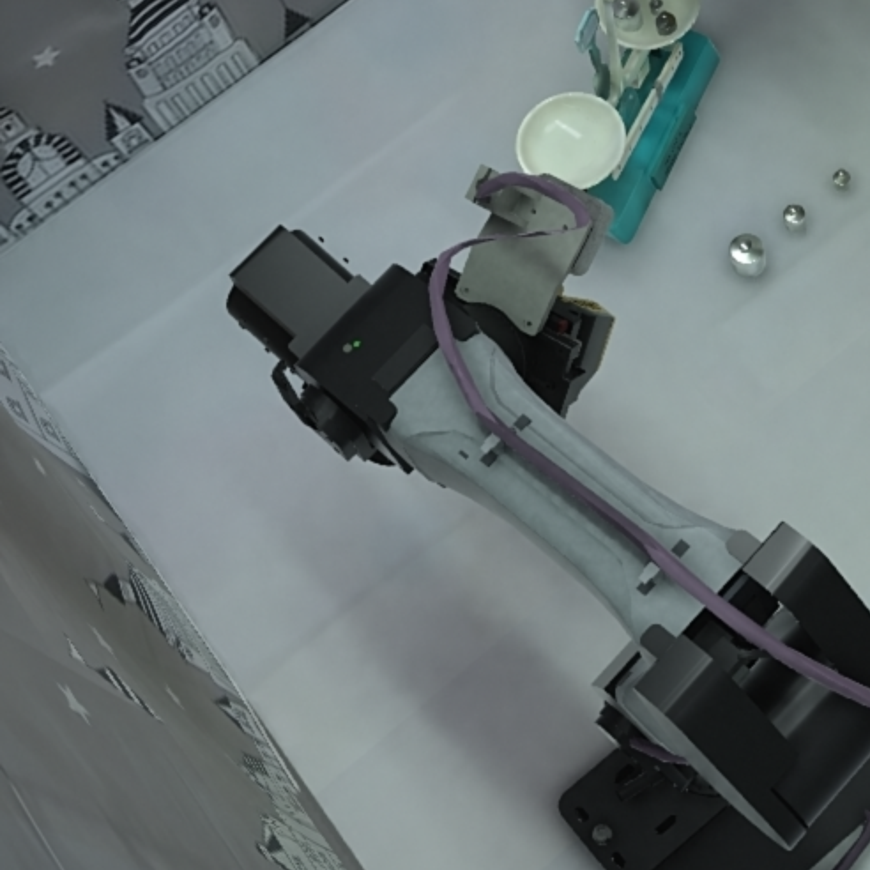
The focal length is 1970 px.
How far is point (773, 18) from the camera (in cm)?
137.8
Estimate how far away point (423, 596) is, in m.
1.27
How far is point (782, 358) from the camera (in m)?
1.28
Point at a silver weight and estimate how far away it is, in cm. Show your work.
Position in the image: (740, 253)
Endpoints: (747, 233), (747, 277)
Span in pixels = 277 - 233 = 44 px
Physical span ~ 2.9 cm
Distance = focal length * physical span / span in pixels = 1970 * 2.9 / 44 = 129.8 cm
